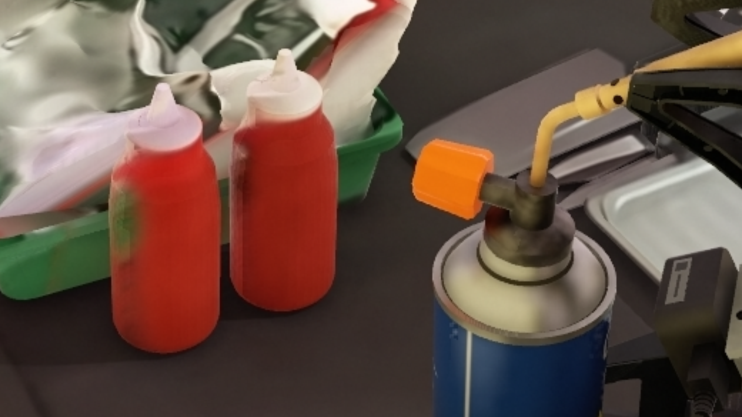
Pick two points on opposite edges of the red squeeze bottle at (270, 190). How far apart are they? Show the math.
Real size ≈ 5.4 cm
Edge pixels: (229, 190), (337, 190)
Size in pixels = 337 - 229 = 108 px
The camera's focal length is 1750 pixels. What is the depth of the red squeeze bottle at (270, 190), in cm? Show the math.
Distance = focal length * real size / size in pixels = 1750 * 5.4 / 108 = 87.5 cm
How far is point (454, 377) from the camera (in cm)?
65.4
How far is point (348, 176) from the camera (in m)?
0.952
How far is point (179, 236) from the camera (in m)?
0.839
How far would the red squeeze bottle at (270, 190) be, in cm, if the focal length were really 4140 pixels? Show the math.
Distance = focal length * real size / size in pixels = 4140 * 5.4 / 108 = 207.0 cm
